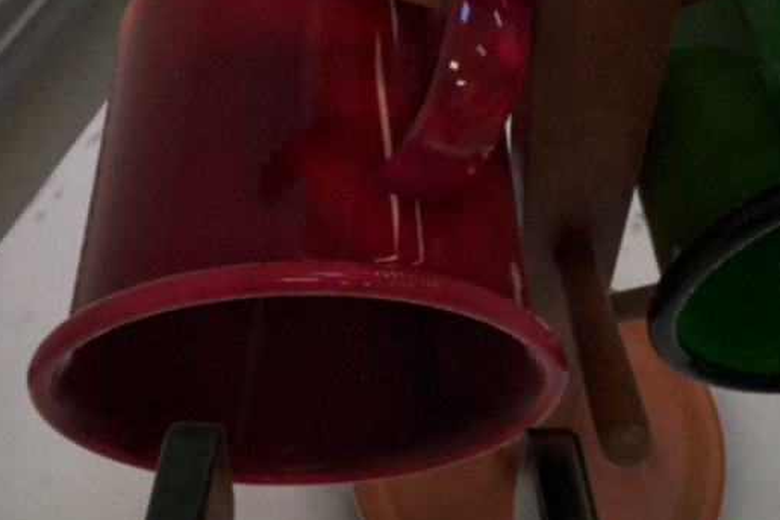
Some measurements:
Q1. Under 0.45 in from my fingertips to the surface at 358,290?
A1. no

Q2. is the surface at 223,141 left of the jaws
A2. yes

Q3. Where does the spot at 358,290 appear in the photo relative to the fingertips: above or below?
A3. above

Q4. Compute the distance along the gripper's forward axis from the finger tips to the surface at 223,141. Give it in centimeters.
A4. 4.7 cm

